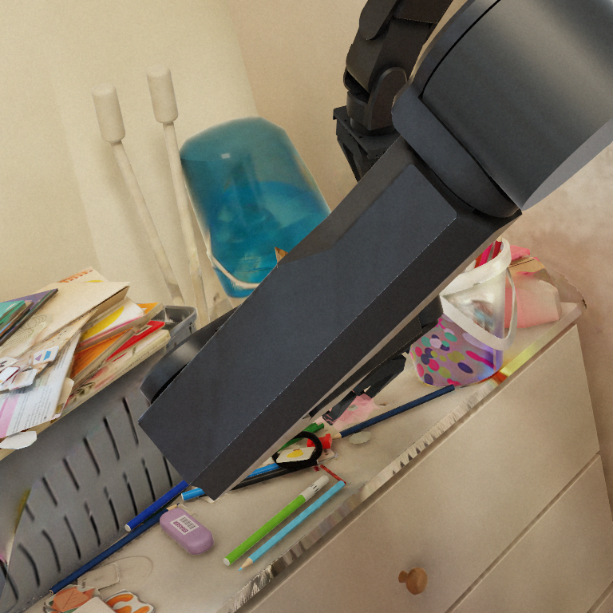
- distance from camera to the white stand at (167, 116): 5.0 feet
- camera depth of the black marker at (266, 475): 4.1 feet
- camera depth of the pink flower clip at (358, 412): 4.0 feet
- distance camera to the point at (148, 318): 4.1 feet
